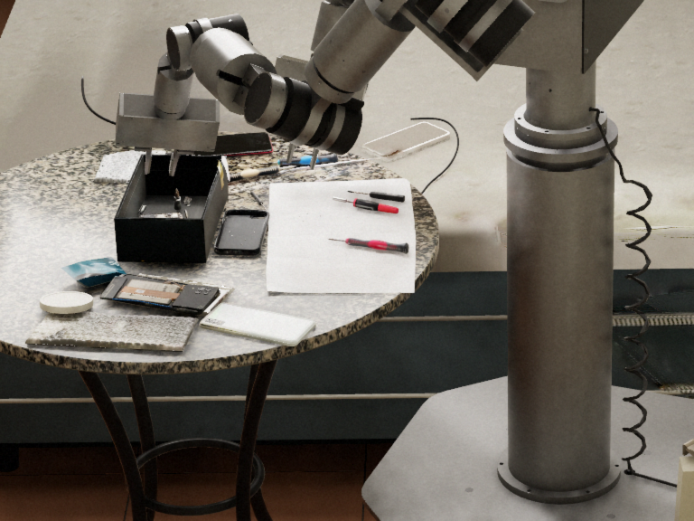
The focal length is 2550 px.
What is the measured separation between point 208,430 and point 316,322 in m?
1.014

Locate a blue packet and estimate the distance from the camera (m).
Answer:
(90, 272), 3.761 m

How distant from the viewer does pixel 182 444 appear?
165.38 inches

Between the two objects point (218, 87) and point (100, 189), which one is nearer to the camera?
point (218, 87)

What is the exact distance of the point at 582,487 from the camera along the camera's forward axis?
3.920m

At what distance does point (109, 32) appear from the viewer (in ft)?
17.355

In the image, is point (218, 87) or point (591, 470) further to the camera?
point (591, 470)

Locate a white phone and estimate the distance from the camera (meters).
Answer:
(277, 328), 3.628 meters

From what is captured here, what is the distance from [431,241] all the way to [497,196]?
664 mm

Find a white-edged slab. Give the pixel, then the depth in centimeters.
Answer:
(421,137), 473.8 centimeters

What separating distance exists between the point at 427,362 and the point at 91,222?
82.3 cm

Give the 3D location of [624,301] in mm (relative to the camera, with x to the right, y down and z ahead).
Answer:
(488, 72, 4482)

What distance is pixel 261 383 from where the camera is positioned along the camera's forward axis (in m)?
3.872

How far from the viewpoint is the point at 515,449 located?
393.1cm

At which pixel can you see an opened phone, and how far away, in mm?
(141, 288), 3737 mm

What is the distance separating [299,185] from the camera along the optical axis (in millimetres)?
4068

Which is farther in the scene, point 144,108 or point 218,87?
point 144,108

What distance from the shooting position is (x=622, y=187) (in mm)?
4538

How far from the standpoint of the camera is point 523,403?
3.876m

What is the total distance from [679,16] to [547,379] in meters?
1.631

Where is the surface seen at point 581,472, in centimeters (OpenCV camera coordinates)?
(35.9, 32.4, 390.7)

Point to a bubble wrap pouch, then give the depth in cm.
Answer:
(140, 334), 362.0 cm
